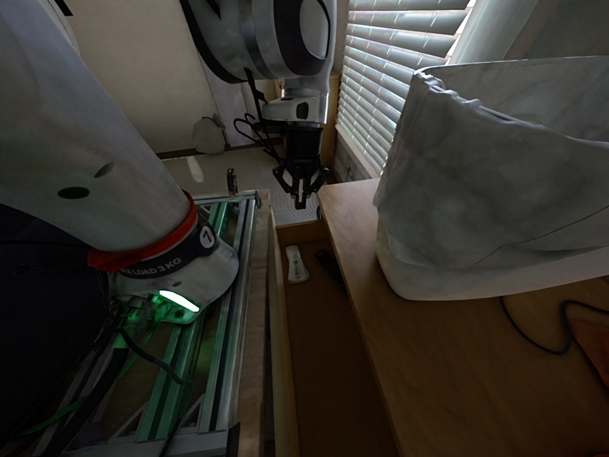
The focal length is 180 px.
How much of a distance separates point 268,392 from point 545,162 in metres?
1.096

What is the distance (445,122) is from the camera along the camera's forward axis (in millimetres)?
130

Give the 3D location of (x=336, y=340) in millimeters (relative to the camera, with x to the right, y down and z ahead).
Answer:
(84, 298, 469)

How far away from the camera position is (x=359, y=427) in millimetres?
371

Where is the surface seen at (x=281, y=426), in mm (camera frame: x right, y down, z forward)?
(-33, 290, 258)

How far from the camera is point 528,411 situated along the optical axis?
0.228m

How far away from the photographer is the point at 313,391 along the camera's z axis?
40.8cm

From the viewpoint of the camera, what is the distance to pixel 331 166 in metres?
1.904

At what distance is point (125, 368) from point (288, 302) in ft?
1.156

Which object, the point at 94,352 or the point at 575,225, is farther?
the point at 94,352

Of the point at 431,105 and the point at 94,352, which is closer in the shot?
the point at 431,105

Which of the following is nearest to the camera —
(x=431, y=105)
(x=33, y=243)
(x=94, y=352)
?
(x=431, y=105)

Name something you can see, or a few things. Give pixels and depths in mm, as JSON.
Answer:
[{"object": "waste bin bag", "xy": [452, 201], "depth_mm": 123}, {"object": "white remote control", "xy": [296, 269], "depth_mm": 569}]

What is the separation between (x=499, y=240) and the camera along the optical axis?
0.376 feet

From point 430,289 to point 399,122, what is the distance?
0.198 m

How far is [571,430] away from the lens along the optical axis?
8.54 inches

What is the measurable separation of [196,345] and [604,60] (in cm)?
65.0

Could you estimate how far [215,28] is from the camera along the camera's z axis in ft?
0.728
